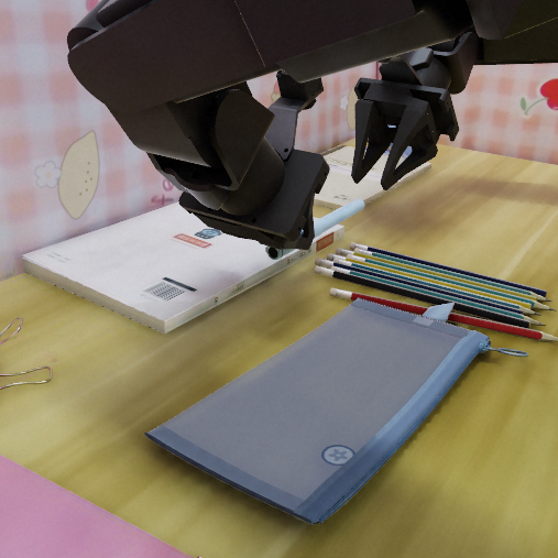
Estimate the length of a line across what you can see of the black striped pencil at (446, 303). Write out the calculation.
Real span ≈ 18.8 cm
Opposite edges: (314, 269), (529, 325)
Span in the image = √((529 - 314)² + (325 - 269)²) = 222 px
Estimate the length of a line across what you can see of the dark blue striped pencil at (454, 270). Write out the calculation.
Real span ≈ 18.8 cm
Opposite edges: (350, 244), (546, 294)
Span in the image = √((546 - 350)² + (294 - 244)²) = 202 px
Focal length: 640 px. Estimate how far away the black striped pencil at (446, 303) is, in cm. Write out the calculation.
Depth = focal length · real span / span in the image = 640 · 18.8 / 222 = 54.2 cm
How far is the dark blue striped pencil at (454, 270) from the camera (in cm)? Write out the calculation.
Depth = focal length · real span / span in the image = 640 · 18.8 / 202 = 59.6 cm
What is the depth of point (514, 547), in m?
0.302
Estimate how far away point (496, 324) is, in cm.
49.0
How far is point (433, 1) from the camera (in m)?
0.198
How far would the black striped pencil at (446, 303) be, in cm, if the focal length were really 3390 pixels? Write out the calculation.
Depth = focal length · real span / span in the image = 3390 · 18.8 / 222 = 287.1 cm
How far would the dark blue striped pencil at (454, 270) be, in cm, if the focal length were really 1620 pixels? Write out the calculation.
Depth = focal length · real span / span in the image = 1620 · 18.8 / 202 = 150.8 cm
